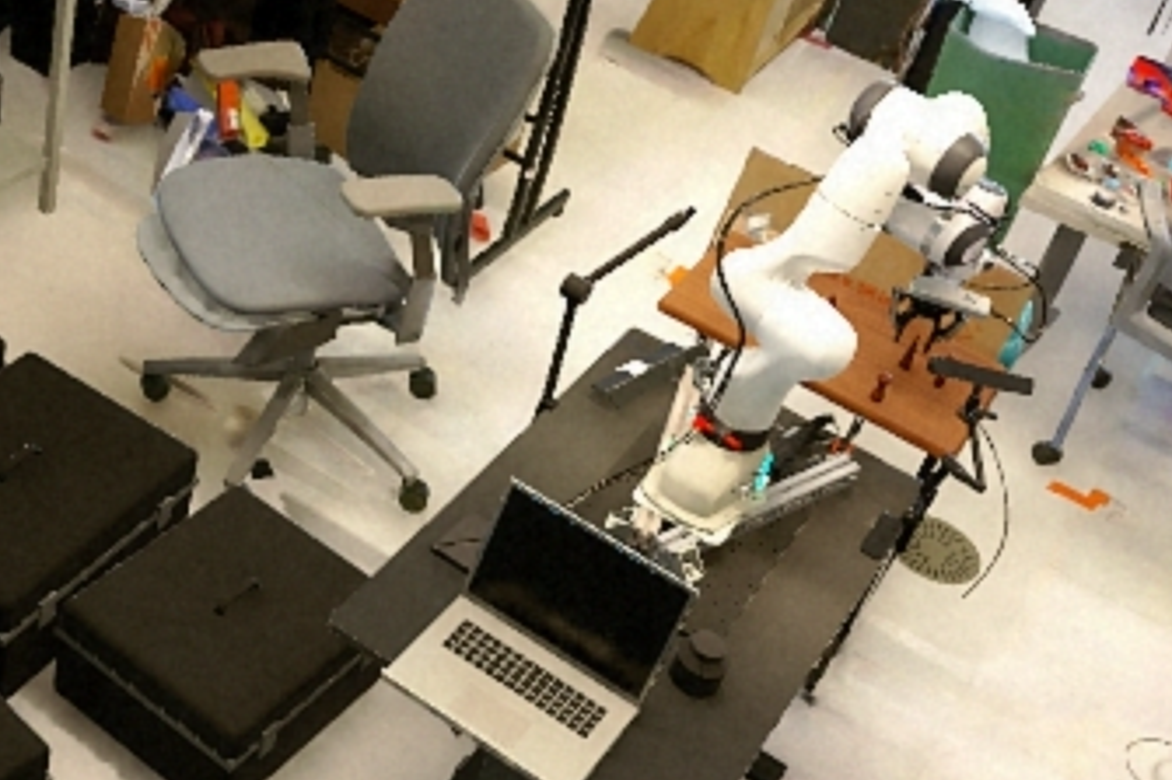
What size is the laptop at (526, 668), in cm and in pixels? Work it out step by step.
Physical size ≈ 34.0 cm
Endpoints: (476, 744), (612, 539)
Size in pixels = √((612 - 476)² + (744 - 539)²) = 246 px
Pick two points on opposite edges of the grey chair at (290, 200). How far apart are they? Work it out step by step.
Physical size ≈ 65.3 cm
Endpoints: (173, 167), (468, 252)
Size in pixels = √((468 - 173)² + (252 - 167)²) = 307 px
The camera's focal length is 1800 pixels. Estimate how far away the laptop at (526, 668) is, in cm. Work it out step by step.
Depth = focal length · physical size / size in pixels = 1800 · 34.0 / 246 = 248.8 cm
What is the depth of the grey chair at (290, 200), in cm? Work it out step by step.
Depth = focal length · physical size / size in pixels = 1800 · 65.3 / 307 = 382.9 cm
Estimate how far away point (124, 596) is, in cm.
321.8
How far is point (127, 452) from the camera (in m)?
3.452
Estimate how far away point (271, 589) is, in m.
3.300
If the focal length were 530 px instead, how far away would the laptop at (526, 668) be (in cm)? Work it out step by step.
Depth = focal length · physical size / size in pixels = 530 · 34.0 / 246 = 73.3 cm
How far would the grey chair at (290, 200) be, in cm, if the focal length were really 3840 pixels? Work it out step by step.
Depth = focal length · physical size / size in pixels = 3840 · 65.3 / 307 = 816.8 cm
